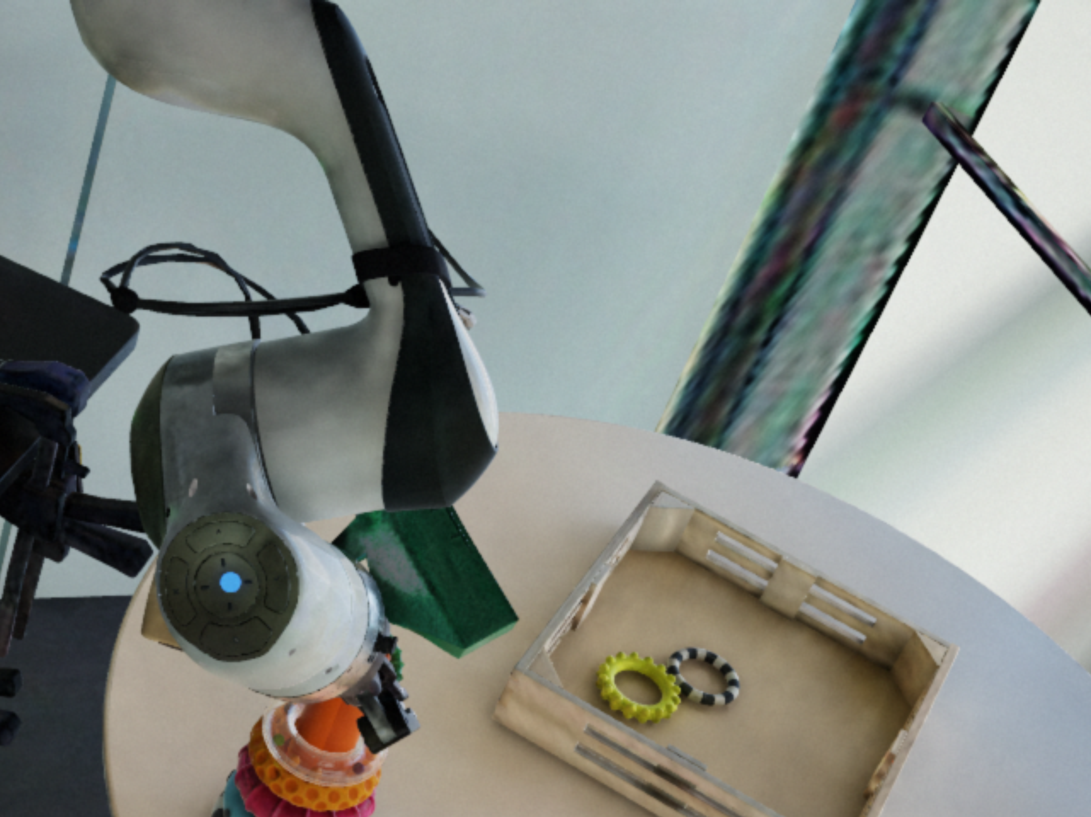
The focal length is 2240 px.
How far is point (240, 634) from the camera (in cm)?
106.8
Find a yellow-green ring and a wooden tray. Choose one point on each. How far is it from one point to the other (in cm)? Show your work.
Yellow-green ring: pixel (610, 688), depth ≈ 171.2 cm
Wooden tray: pixel (799, 744), depth ≈ 174.6 cm
Offset across the image ≈ 15.8 cm
Depth offset = 174.6 − 171.2 = 3.4 cm
Straight-line distance = √(offset across the image² + depth offset²) = √(15.8² + 3.4²) = 16.2 cm
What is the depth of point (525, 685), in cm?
164.4
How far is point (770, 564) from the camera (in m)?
1.919
